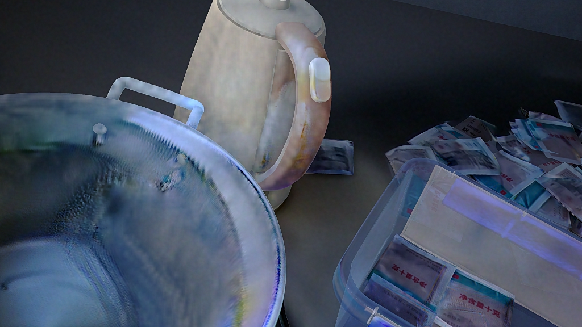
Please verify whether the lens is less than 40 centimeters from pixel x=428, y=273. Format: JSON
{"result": false}
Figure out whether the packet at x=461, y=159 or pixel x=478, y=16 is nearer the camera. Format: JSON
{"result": "packet at x=461, y=159"}
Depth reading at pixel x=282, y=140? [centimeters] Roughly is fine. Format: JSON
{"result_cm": 59}
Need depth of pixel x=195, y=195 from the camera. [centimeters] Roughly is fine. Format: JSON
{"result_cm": 52}
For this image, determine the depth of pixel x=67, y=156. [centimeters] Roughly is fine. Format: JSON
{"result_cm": 53}
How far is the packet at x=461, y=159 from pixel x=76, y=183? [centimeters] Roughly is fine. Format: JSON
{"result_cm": 54}
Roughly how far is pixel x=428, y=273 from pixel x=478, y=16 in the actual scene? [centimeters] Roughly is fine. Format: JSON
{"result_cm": 85}
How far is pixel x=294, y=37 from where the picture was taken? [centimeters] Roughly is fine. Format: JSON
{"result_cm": 51}
